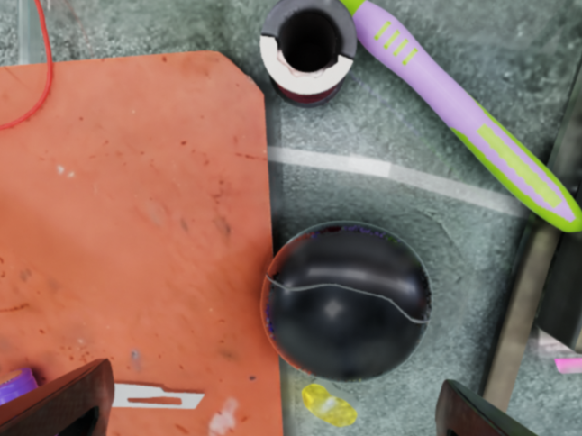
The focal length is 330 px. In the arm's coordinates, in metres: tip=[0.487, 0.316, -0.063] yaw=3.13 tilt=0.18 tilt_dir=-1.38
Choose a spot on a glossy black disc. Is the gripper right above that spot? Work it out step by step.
Glossy black disc: at (350, 279)
Going straight down, the gripper lands at: (280, 335)
Gap right in the image: about 0.024 m
Gap up in the image: about 0.024 m
Image right, in the arm's axes = (cos(yaw), sin(yaw)) = (cos(3.13), sin(3.13)) = (-1.000, 0.012)
Image up, in the arm's axes = (-sin(yaw), cos(yaw)) = (-0.012, -1.000)
Move = gap right * image right + gap up * image up = 0.024 * (-1.000, 0.012) + 0.024 * (-0.012, -1.000) = (-0.024, -0.024) m
Goal = tip + move = (0.487, 0.316) + (-0.024, -0.024) = (0.463, 0.292) m
Length of the move = sqrt((-0.024)^2 + (-0.024)^2) = 0.034 m
Lined up (within 0.02 m)? 0.034 >= 0.02, so no
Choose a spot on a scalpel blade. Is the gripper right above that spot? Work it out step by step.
Scalpel blade: at (149, 390)
Going straight down, the gripper lands at: (280, 335)
Gap right in the image: about -0.059 m
Gap up in the image: about -0.041 m
Image right, in the arm's axes = (cos(yaw), sin(yaw)) = (cos(3.13), sin(3.13)) = (-1.000, 0.012)
Image up, in the arm's axes = (-sin(yaw), cos(yaw)) = (-0.012, -1.000)
Move = gap right * image right + gap up * image up = -0.059 * (-1.000, 0.012) + (-0.041) * (-0.012, -1.000) = (0.059, 0.040) m
Goal = tip + move = (0.487, 0.316) + (0.059, 0.040) = (0.546, 0.356) m
Length of the move = sqrt(0.059^2 + 0.040^2) = 0.071 m
Lined up (within 0.02 m)? 0.071 >= 0.02, so no
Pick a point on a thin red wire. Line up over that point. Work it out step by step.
Thin red wire: at (44, 28)
Going straight down, the gripper lands at: (280, 335)
Gap right in the image: about -0.095 m
Gap up in the image: about 0.108 m
Image right, in the arm's axes = (cos(yaw), sin(yaw)) = (cos(3.13), sin(3.13)) = (-1.000, 0.012)
Image up, in the arm's axes = (-sin(yaw), cos(yaw)) = (-0.012, -1.000)
Move = gap right * image right + gap up * image up = -0.095 * (-1.000, 0.012) + 0.108 * (-0.012, -1.000) = (0.094, -0.109) m
Goal = tip + move = (0.487, 0.316) + (0.094, -0.109) = (0.581, 0.207) m
Length of the move = sqrt(0.094^2 + (-0.109)^2) = 0.144 m
Lined up already (within 0.02 m)? 0.144 >= 0.02, so no
